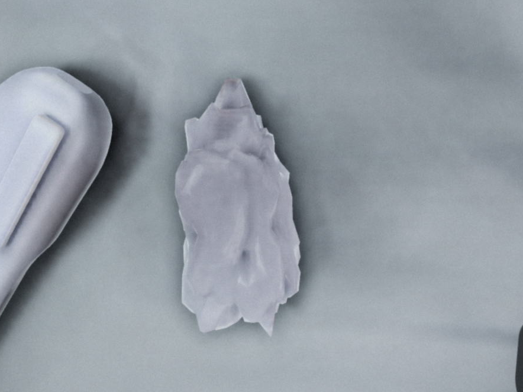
- how far sideways is the spot at pixel (x=158, y=39) from the tool tip
(in cm)
- 1.8 cm to the left
- Is the fingertip distance to the spot at pixel (x=38, y=57) shorter than 20 cm?
- Yes
- Up or down in my own frame, to aim at the spot at pixel (x=174, y=353)?
- Down
- fingertips to the spot at pixel (x=174, y=353), forward component along the approach axis only in cm?
- 5.2 cm
- How far in front of the tool tip does the spot at pixel (x=158, y=39) sit along the approach axis, ignoring sideways offset in cm?
- 4.5 cm
- L/R offset to the spot at pixel (x=174, y=353) from the tips in cm?
- 1.8 cm to the left
